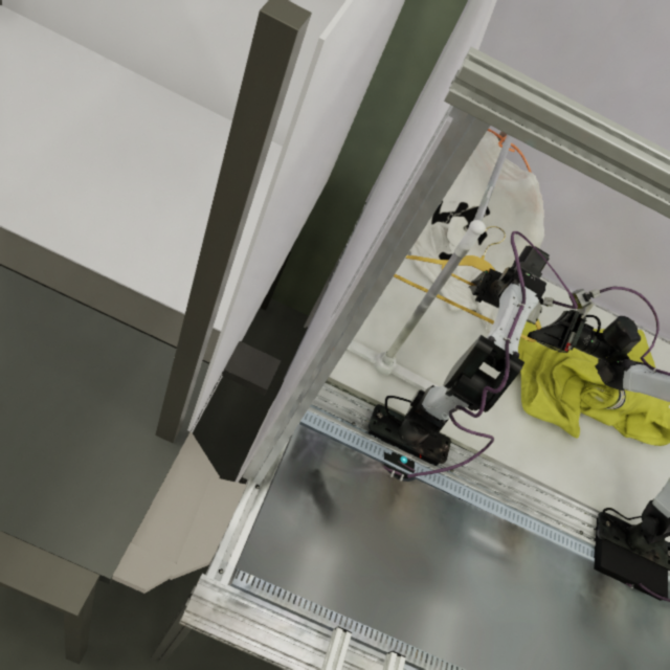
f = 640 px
Depth-wise, the clothes rack at x=384, y=365 exceeds point x=572, y=128 by 1.01 metres.
The camera sees point x=17, y=353 at a depth of 1.33 metres.
Measured from the camera, point x=489, y=423 is 1.64 metres away.
As the crow flies, point x=10, y=325 to the clothes rack at x=384, y=365 is 0.85 metres.
Judging by eye, point x=139, y=418 is 1.34 metres from the camera.
Out of point x=10, y=325 and point x=579, y=373, the one further from the camera is point x=579, y=373.
In camera coordinates, point x=292, y=281 has a depth of 2.49 metres.
